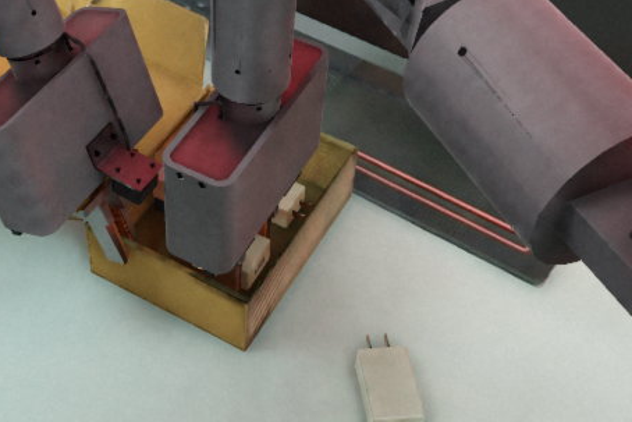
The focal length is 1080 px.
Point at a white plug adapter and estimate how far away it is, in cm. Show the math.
Location: (387, 385)
Opposite edges: (360, 385), (413, 374)
Size in pixels = sqrt((413 - 360)**2 + (385 - 374)**2) = 54 px
Actual size ~ 3.6 cm
Depth = focal length * actual size / size in pixels = 1080 * 3.6 / 54 = 72.0 cm
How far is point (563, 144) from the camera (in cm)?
38.5
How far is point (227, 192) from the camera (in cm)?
60.5
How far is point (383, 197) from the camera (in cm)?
84.6
